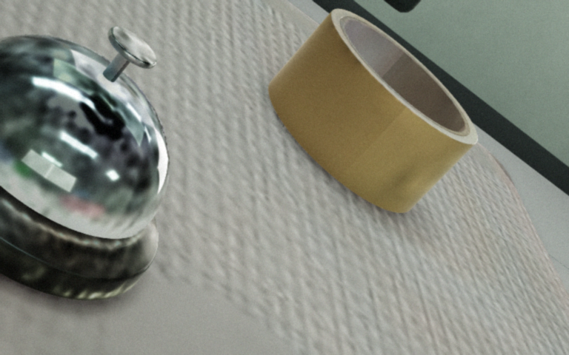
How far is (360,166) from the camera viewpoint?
498 millimetres

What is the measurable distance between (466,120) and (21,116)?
30.4cm

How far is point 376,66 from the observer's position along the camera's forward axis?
1.856 ft

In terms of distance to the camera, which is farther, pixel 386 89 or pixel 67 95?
pixel 386 89

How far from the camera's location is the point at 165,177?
311 mm

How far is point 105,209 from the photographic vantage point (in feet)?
0.953

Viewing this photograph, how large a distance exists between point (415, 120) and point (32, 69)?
0.233m

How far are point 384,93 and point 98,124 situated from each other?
21.8 cm

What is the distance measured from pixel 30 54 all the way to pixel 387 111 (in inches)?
8.79

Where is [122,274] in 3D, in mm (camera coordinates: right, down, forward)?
(-44, 26, 303)

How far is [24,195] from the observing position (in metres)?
0.282

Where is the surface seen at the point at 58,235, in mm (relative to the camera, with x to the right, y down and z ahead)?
(-58, 15, 290)

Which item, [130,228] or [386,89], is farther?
[386,89]

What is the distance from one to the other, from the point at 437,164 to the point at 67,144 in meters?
0.257

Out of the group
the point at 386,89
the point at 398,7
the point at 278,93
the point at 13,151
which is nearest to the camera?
the point at 13,151

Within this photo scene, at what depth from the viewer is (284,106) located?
1.674 ft

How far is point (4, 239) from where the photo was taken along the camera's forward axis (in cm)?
27.9

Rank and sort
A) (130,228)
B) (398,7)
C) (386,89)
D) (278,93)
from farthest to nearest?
(398,7)
(278,93)
(386,89)
(130,228)

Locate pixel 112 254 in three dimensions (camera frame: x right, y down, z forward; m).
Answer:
(-0.046, 0.021, 0.302)

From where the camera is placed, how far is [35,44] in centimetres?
29.9

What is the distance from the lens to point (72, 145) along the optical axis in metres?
0.283

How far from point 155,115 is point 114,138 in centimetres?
2.5

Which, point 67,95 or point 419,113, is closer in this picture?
point 67,95
